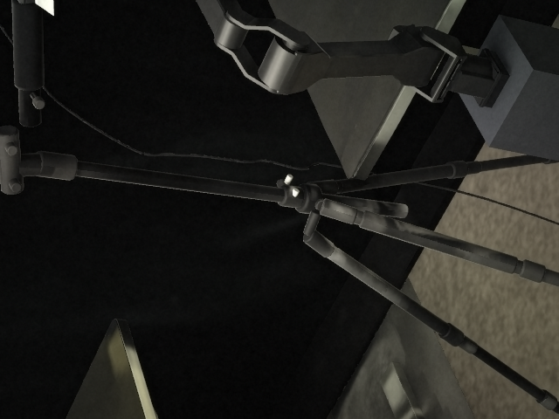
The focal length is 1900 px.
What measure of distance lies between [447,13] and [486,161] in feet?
1.511

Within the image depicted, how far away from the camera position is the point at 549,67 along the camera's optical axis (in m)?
2.703

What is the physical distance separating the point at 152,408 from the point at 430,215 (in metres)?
0.883

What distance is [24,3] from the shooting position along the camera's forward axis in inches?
104.21

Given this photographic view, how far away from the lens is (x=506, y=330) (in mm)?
4008

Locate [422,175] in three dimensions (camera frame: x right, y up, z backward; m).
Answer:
(0.240, 0.058, -3.197)

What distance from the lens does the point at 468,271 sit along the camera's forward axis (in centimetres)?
417.3

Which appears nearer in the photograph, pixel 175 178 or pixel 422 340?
pixel 175 178

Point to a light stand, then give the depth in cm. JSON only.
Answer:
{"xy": [37, 165], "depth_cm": 276.9}

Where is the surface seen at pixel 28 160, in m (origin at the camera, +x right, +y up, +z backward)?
(-0.365, 0.072, -2.762)

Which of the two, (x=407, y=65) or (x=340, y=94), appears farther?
(x=340, y=94)

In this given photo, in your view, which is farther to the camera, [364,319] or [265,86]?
[364,319]

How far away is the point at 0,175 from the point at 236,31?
454mm

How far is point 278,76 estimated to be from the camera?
252.5 cm

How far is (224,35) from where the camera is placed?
2541 mm

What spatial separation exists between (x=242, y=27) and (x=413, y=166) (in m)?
1.926

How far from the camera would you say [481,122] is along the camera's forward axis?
2.775 metres

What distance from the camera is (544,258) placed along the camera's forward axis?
392.3cm
